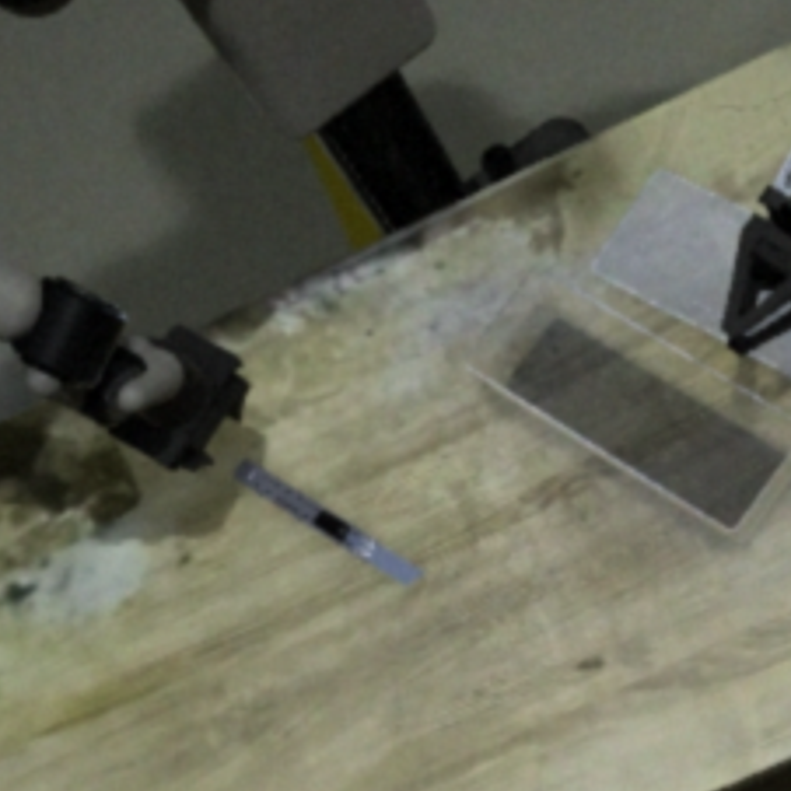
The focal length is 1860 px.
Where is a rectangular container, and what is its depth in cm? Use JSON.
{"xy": [750, 460], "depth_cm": 152.7}
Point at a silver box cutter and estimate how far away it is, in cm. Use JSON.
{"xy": [246, 477], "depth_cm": 161.8}
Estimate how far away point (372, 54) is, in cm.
156.9
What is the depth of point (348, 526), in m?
1.58
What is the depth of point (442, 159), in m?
1.94
